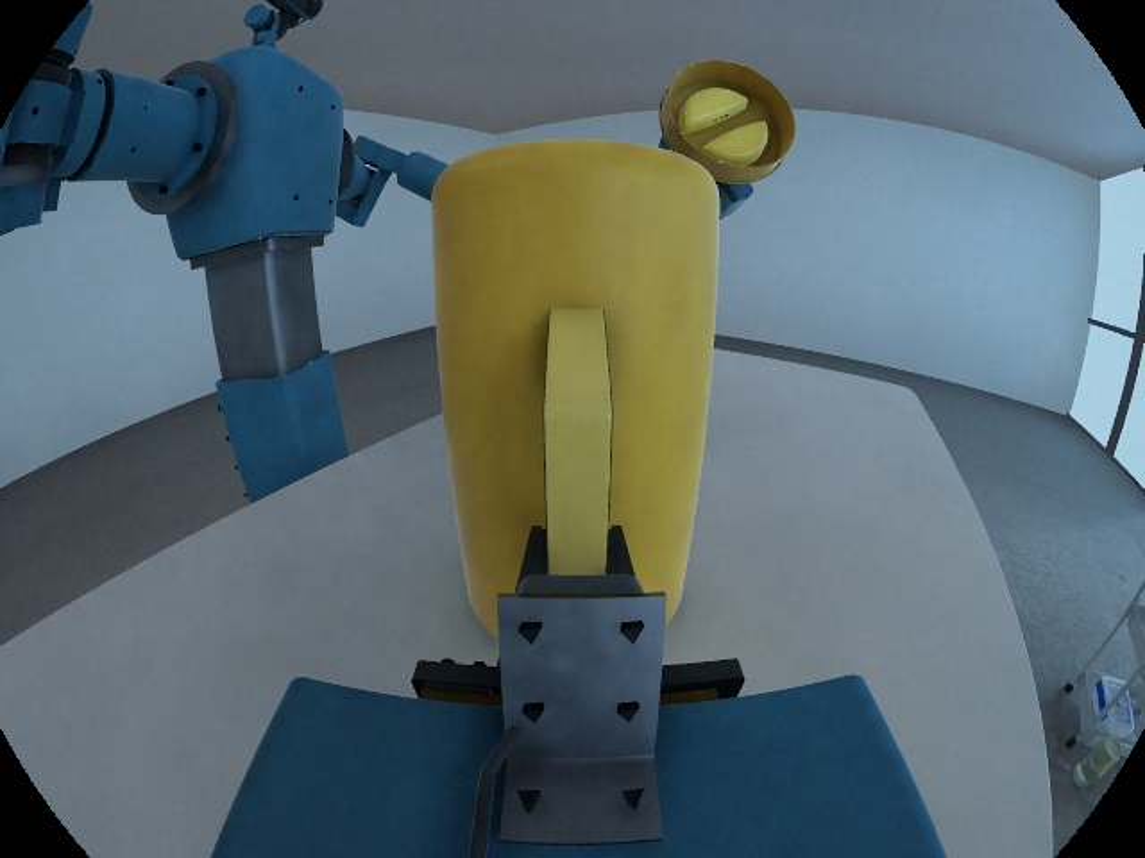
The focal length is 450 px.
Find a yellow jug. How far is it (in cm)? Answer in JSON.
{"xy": [594, 295], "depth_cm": 15.2}
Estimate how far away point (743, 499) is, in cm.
40.5
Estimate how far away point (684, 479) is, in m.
0.205
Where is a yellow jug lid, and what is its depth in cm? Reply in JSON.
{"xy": [695, 92], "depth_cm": 38.6}
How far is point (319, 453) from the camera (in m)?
0.563
